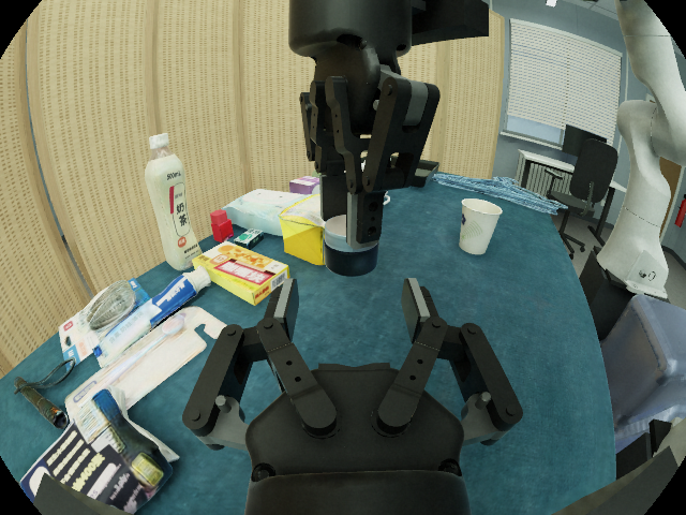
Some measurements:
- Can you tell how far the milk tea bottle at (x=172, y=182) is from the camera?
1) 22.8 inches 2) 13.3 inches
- 2) 13.3 inches
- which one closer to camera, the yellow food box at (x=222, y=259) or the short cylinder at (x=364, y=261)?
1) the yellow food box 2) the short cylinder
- 2) the short cylinder
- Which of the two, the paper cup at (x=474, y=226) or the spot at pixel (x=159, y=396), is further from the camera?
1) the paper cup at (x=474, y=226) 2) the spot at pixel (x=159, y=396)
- 1) the paper cup at (x=474, y=226)
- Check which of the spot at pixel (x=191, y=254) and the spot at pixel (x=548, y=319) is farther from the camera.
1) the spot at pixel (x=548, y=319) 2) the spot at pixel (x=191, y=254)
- 2) the spot at pixel (x=191, y=254)
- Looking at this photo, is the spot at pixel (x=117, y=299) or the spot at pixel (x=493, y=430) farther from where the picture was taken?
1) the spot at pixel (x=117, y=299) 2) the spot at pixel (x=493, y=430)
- 1) the spot at pixel (x=117, y=299)
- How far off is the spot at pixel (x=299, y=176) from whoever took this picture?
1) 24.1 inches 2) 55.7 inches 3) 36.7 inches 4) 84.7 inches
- 2) 55.7 inches
